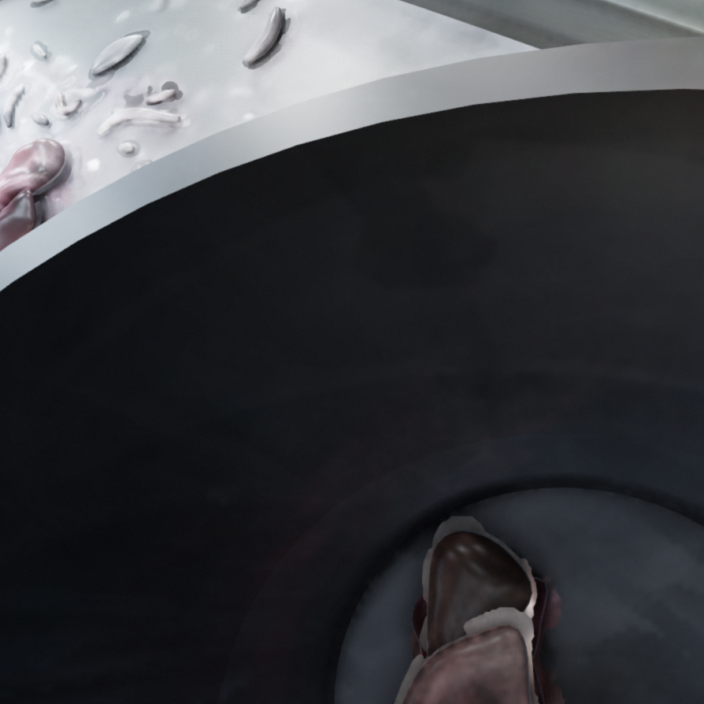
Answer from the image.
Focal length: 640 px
1. Taking the spot at pixel (101, 383) as the closer one, how much farther is the dark brown organ at (460, 594)? Use cm. Return JSON.
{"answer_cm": 11.7}
2. How do the long pink trimming at (46, 158) and the spot at pixel (346, 540) compare, which is closer to the camera? Return JSON.
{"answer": "spot at pixel (346, 540)"}
3. how far away is the spot at pixel (199, 210) from the camera in this shot
Use cm. Return JSON.
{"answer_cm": 10.0}
4. What's the camera's distance to the scrap shred at (270, 38)? Use cm. Return JSON.
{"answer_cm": 40.8}
5. How far away does the spot at pixel (201, 393) sit from the point where this was shot? Use cm. Return JSON.
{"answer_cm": 14.2}
6. For this image, determine the depth of the spot at pixel (502, 651). Use cm. Return JSON.
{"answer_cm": 22.1}
7. Distance from the scrap shred at (270, 38) to the long pink trimming at (46, 158)? Use cm. Return JSON.
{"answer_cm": 16.5}
